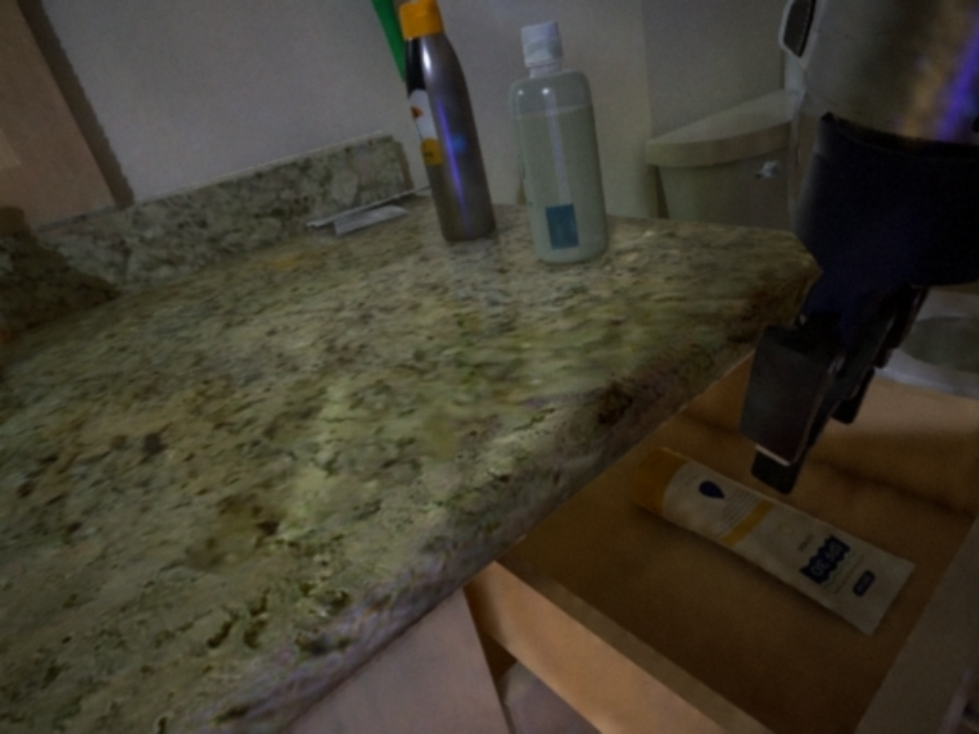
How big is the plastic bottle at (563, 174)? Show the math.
Real size ≈ 13.7 cm
Opposite edges: (543, 61), (579, 261)
Size in the image = sqrt((579 - 543)^2 + (261 - 61)^2) = 203 px
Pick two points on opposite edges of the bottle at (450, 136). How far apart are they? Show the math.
Real size ≈ 5.1 cm
Opposite edges: (419, 144), (476, 131)
Size in the image = sqrt((476 - 419)^2 + (144 - 131)^2) = 58 px
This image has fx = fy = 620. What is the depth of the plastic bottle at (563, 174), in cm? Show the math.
Depth = focal length * real size / size in the image = 620 * 13.7 / 203 = 41.8 cm
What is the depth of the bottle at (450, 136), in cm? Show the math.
Depth = focal length * real size / size in the image = 620 * 5.1 / 58 = 54.5 cm
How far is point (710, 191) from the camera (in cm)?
104.7
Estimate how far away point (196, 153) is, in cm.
65.2
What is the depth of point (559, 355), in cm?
34.5
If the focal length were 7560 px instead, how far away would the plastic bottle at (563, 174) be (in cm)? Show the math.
Depth = focal length * real size / size in the image = 7560 * 13.7 / 203 = 510.2 cm
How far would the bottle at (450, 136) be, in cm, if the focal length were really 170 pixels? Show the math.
Depth = focal length * real size / size in the image = 170 * 5.1 / 58 = 14.9 cm
